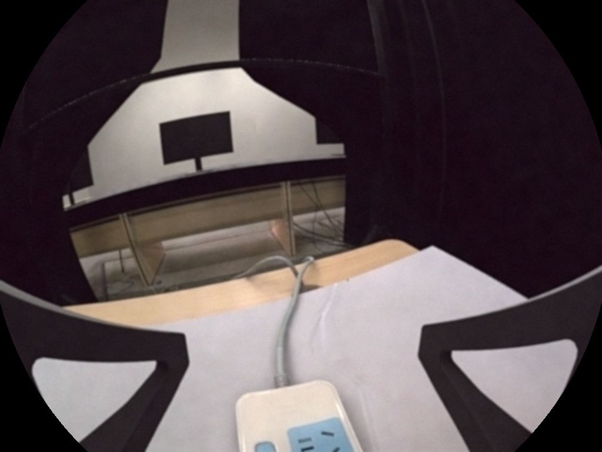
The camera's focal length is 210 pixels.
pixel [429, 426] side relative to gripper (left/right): Right.
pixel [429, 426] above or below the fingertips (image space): Below.
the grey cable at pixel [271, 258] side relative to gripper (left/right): Left.
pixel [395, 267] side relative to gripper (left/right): Right.
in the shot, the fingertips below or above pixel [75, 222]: Below.
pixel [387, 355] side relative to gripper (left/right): Right.
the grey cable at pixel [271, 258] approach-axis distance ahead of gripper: 24.7 centimeters.
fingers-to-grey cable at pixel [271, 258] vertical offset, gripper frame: Up: 2.3 centimeters.
